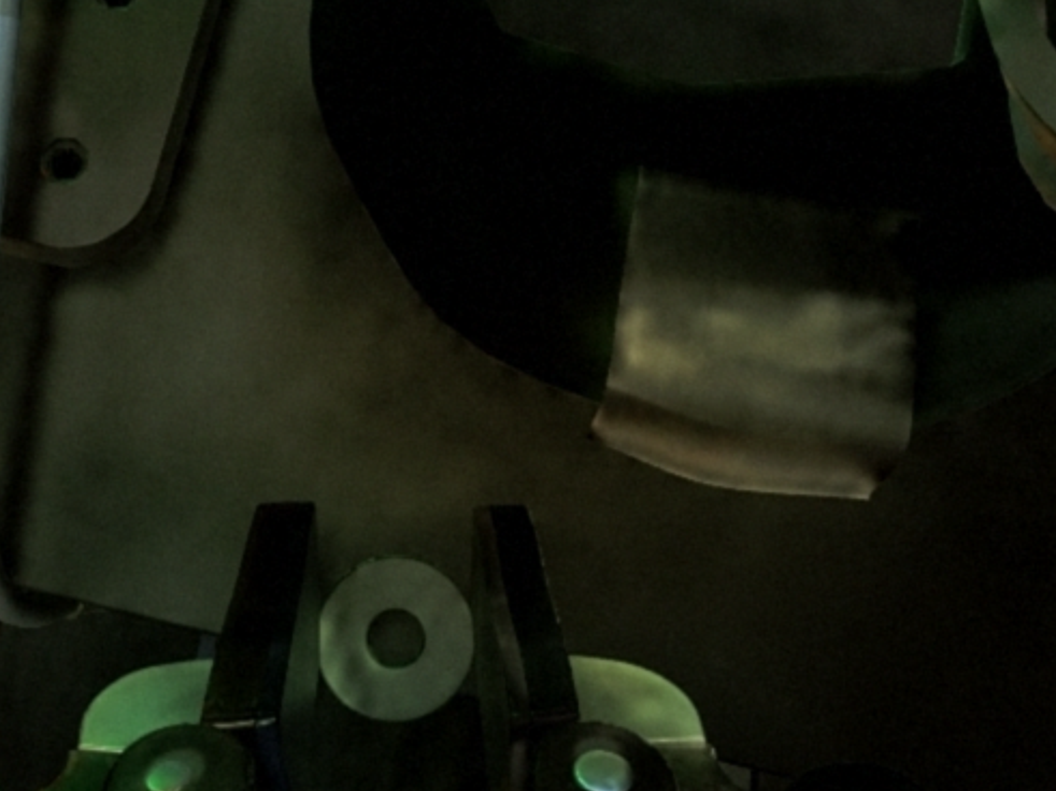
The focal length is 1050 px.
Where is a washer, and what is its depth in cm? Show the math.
Position in the image: (379, 693)
Edges: (396, 555), (396, 722)
Apparent span = 722 − 555 = 167 px
Real span ≈ 2.0 cm
Depth = focal length × real span ÷ apparent span = 1050 × 2.0 ÷ 167 = 12.6 cm
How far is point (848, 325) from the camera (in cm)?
14.0
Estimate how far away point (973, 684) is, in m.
0.140
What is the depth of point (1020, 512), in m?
0.144
